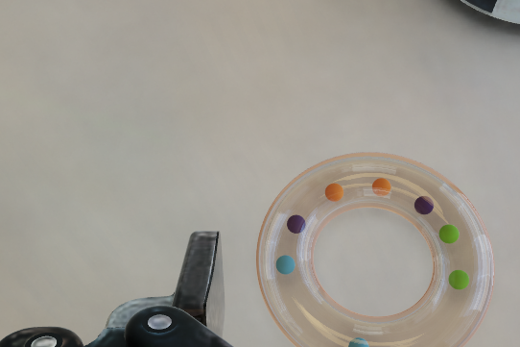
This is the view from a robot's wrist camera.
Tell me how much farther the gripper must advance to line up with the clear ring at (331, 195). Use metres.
0.075 metres

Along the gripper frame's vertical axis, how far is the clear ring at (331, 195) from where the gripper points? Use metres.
down by 0.020 metres

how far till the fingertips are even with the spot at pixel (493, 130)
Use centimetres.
11.5 centimetres

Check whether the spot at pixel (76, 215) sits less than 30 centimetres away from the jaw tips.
yes

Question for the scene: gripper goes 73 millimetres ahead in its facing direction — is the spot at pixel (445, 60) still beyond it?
yes

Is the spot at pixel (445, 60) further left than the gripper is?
no

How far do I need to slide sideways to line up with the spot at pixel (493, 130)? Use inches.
right by 2.3 inches

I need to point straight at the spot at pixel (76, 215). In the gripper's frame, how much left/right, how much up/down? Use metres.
left by 0.109 metres; down by 0.037 metres

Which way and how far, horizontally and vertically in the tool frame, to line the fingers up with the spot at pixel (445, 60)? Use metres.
right by 0.042 metres; up by 0.017 metres

